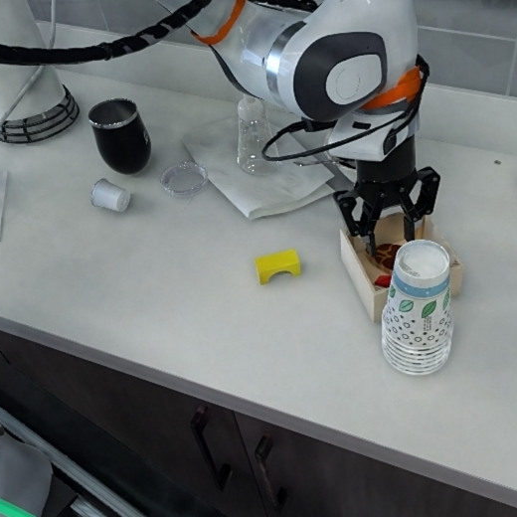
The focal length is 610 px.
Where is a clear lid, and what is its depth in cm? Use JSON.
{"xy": [178, 180], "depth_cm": 106.3}
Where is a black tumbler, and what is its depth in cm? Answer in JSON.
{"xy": [113, 141], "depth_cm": 101.1}
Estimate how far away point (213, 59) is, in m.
1.175
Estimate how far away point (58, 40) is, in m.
1.288
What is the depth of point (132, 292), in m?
0.894
